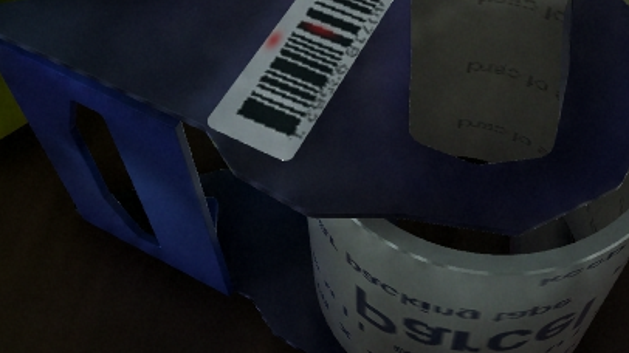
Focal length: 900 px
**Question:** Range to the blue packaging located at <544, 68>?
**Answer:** 0.140 m.

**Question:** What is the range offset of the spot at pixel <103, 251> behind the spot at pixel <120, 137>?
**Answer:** 0.042 m.

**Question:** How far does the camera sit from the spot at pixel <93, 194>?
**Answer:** 0.153 m.

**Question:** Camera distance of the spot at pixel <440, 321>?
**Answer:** 0.117 m.

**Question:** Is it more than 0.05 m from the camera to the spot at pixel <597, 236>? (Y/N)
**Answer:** Y.

